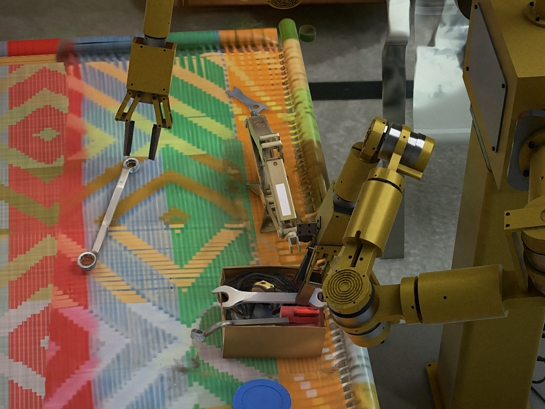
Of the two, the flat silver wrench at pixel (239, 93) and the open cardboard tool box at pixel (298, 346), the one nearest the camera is the open cardboard tool box.
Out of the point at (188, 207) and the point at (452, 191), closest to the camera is the point at (188, 207).
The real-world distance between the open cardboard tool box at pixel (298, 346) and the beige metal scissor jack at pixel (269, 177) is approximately 35 centimetres.
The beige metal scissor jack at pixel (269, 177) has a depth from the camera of 299 centimetres.
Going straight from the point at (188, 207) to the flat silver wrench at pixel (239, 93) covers 36 centimetres.
